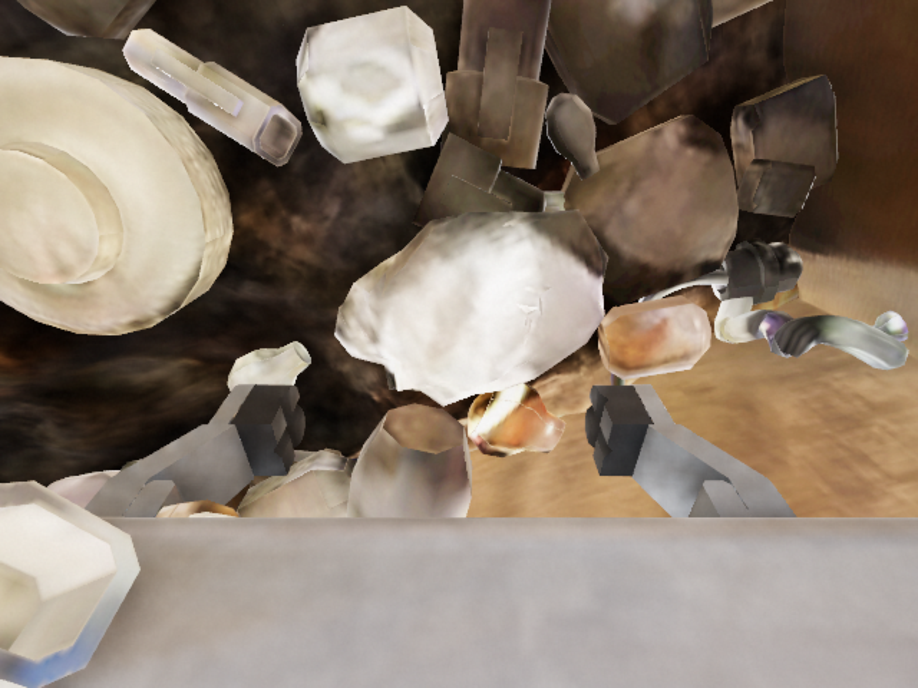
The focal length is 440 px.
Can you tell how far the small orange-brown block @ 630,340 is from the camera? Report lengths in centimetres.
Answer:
19.0cm
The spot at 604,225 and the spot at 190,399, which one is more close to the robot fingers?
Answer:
the spot at 604,225
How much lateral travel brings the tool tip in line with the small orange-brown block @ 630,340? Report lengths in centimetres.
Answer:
right by 7.8cm
